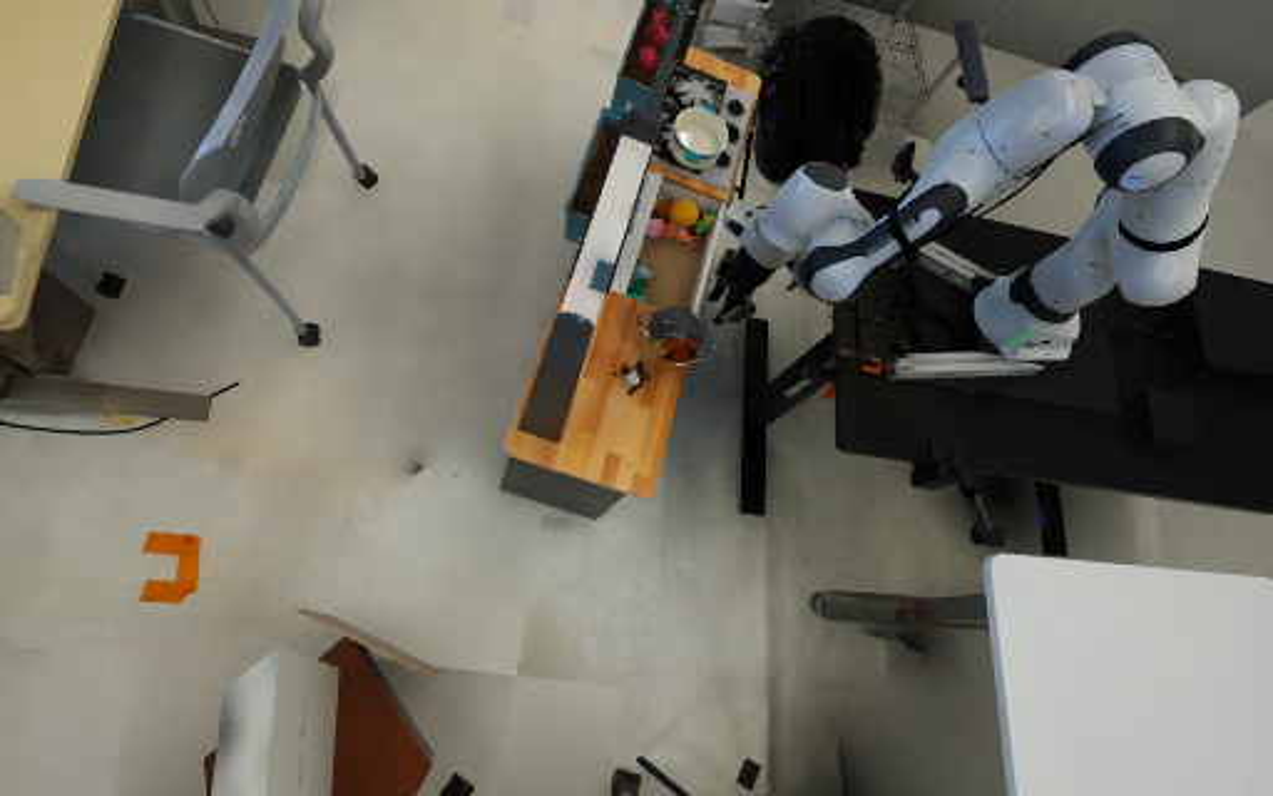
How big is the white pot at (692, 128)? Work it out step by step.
Actual size ≈ 13.4 cm
Edges: (683, 109), (710, 163)
Apparent size = √((710 - 683)² + (163 - 109)²) = 60 px
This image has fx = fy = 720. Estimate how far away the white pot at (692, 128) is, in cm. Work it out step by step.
Distance from the camera = focal length · actual size / apparent size = 720 · 13.4 / 60 = 160.8 cm
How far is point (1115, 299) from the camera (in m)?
1.645
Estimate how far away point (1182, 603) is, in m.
1.404
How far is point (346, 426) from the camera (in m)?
1.842
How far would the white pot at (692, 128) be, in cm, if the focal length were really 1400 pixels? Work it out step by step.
Distance from the camera = focal length · actual size / apparent size = 1400 · 13.4 / 60 = 312.7 cm
